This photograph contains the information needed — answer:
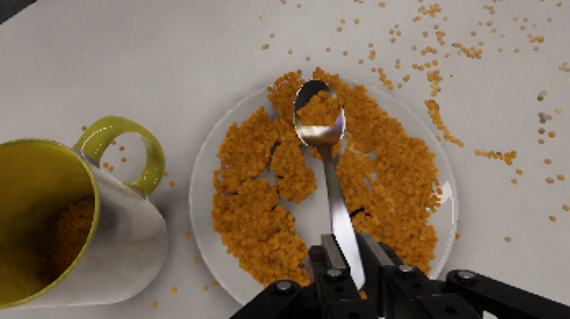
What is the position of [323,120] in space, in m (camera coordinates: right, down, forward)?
(0.024, -0.023, 0.211)

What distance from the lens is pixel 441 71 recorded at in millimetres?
299

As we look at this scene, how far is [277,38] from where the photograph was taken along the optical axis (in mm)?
316

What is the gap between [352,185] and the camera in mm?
244

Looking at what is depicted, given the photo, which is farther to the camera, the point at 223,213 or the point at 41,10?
the point at 41,10

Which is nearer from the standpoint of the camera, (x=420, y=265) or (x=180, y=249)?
(x=420, y=265)

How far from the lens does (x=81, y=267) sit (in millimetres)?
149

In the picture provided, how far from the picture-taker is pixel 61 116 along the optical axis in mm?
289

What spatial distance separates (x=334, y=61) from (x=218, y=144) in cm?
13.0

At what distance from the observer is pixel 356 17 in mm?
324

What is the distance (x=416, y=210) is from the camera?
240 mm

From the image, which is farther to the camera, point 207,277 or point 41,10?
point 41,10

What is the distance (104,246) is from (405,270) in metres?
0.138

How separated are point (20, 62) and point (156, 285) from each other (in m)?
0.245

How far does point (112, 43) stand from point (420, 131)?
11.09 inches

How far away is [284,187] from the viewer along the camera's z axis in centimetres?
25.0

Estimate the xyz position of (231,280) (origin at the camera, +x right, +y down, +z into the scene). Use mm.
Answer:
(-35, 81, 217)
